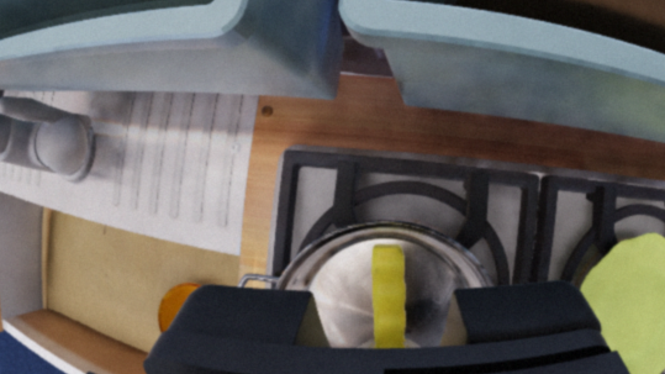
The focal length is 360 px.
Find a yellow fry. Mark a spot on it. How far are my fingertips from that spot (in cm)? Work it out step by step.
Where the fingertips would meet: pixel (388, 346), depth ≈ 14.7 cm
Yellow fry: pixel (388, 301), depth ≈ 13.8 cm
Ahead = object depth - fingertip depth = 13.8 - 14.7 = -0.9 cm
Right of the fingertips ≈ 0.0 cm
Down from the fingertips ≈ -2.6 cm
Straight-line distance = √(ahead² + right² + down²) = √((-0.9)² + 0.0² + (-2.6)²) = 2.8 cm
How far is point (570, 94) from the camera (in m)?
0.07
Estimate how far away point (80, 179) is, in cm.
20.5
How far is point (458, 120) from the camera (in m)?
0.20
